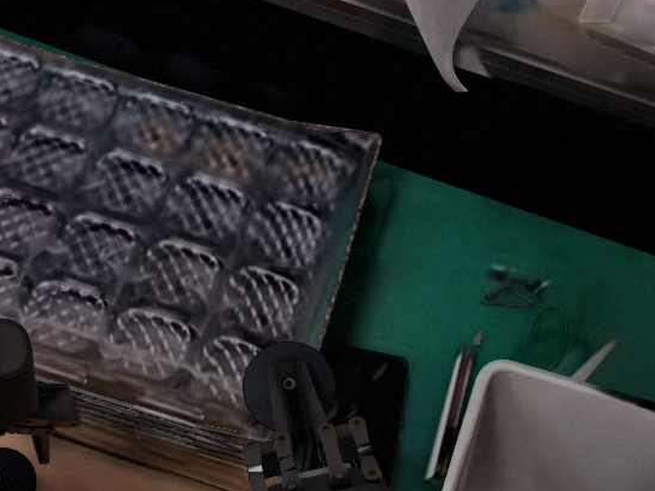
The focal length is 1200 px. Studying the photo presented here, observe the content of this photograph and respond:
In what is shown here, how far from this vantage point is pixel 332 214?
3.481ft

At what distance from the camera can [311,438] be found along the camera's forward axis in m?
0.757

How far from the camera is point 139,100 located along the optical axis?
1118 mm

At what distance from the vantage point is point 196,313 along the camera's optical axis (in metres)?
1.011

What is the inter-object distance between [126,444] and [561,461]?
0.359 metres

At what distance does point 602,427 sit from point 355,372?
21.9cm

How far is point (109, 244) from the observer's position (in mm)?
1035

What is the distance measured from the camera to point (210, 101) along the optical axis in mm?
1121

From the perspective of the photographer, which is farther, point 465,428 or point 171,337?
point 171,337

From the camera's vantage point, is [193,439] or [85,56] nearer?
[193,439]

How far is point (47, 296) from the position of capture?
0.998 m

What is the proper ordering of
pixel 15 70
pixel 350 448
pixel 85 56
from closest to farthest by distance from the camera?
pixel 350 448, pixel 15 70, pixel 85 56

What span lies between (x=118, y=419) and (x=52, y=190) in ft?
0.712

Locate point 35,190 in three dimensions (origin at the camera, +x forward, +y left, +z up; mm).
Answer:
(1055, 257, 49)

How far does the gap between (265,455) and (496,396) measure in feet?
0.928

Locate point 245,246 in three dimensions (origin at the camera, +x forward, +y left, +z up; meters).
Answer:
(1.044, 0.071, -0.001)

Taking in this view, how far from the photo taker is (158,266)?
1.030 m

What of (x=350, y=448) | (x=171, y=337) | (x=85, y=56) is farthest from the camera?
(x=85, y=56)

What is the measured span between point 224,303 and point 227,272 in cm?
3.2

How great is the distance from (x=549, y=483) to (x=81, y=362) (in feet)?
1.306

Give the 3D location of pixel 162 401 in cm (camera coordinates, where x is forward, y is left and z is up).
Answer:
(95.9, 13.3, -12.5)

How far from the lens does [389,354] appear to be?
107.2 centimetres

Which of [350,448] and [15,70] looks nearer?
[350,448]
